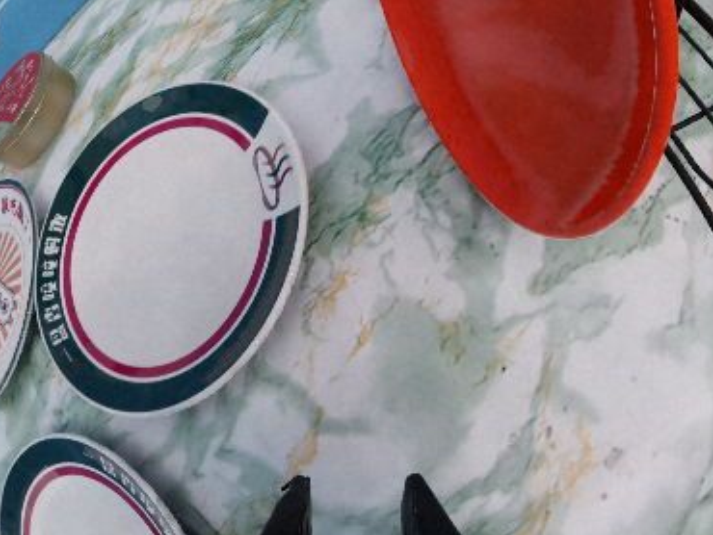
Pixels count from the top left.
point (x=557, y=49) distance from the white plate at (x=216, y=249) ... 16.3 cm
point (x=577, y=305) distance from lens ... 15.8 cm
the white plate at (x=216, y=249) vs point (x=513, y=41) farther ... the white plate at (x=216, y=249)
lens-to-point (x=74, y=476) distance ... 18.9 cm
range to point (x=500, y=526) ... 14.4 cm
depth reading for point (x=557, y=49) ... 10.7 cm
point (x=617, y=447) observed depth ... 14.0 cm
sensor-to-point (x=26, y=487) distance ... 19.3 cm
